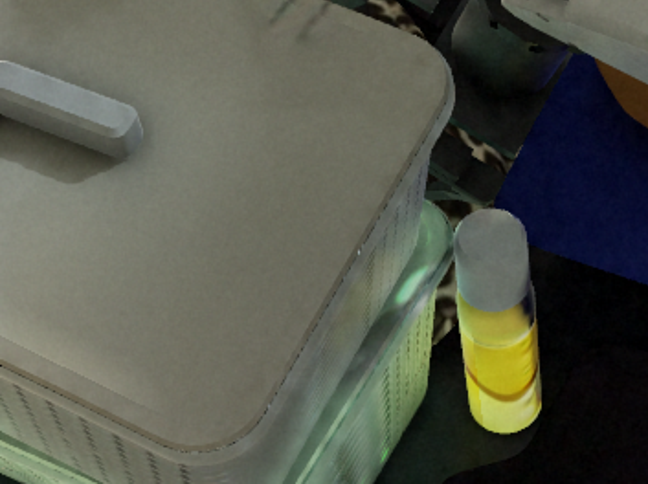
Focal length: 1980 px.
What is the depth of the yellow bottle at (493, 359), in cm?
103.0
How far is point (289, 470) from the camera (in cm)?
89.5
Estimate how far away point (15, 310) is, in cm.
80.2
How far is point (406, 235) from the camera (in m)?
0.930
